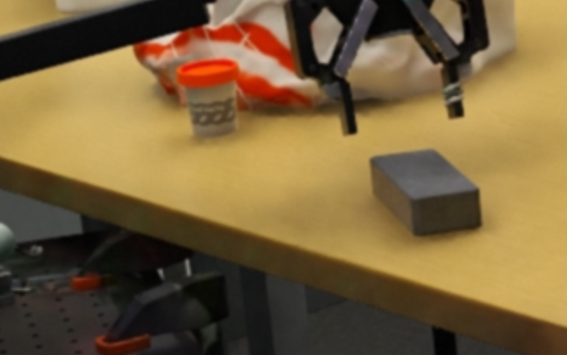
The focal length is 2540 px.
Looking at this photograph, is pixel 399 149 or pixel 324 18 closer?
pixel 399 149

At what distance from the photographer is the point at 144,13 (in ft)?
4.526

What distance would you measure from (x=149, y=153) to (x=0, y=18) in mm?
608

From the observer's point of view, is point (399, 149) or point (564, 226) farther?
point (399, 149)

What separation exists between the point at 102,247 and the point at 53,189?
103 mm

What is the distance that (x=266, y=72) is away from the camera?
2.100 m

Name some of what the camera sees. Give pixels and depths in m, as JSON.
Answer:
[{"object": "dark grey rectangular block", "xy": [434, 182], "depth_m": 1.757}]

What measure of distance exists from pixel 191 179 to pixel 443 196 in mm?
279

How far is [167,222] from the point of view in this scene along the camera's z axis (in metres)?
1.883

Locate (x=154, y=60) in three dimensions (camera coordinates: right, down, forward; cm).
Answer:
(-10.9, -9.9, 215.0)

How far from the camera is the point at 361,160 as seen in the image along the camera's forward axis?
194.2 cm

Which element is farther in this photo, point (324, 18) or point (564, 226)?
point (324, 18)

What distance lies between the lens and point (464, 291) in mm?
1622

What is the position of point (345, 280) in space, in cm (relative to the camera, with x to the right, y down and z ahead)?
(4.2, 7.0, 171.6)

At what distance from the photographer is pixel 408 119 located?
2040 mm

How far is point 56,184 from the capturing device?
2.002 m

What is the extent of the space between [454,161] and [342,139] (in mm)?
128

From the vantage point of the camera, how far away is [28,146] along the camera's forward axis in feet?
6.854
